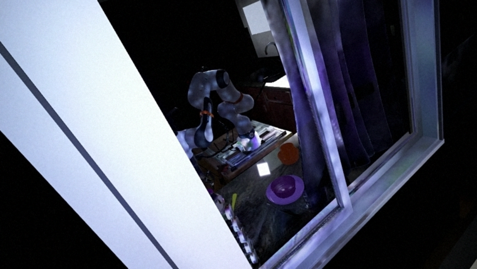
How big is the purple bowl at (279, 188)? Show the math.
Real span ≈ 12.0 cm
Edges: (270, 187), (295, 187)
Apparent span = 295 - 270 = 25 px
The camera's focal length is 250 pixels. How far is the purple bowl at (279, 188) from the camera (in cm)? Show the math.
Depth = focal length × real span / apparent span = 250 × 12.0 / 25 = 120.0 cm
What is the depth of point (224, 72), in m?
1.37
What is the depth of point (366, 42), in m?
0.89
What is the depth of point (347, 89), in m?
0.95
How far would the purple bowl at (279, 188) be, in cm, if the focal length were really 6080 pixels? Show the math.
Depth = focal length × real span / apparent span = 6080 × 12.0 / 25 = 2918.4 cm
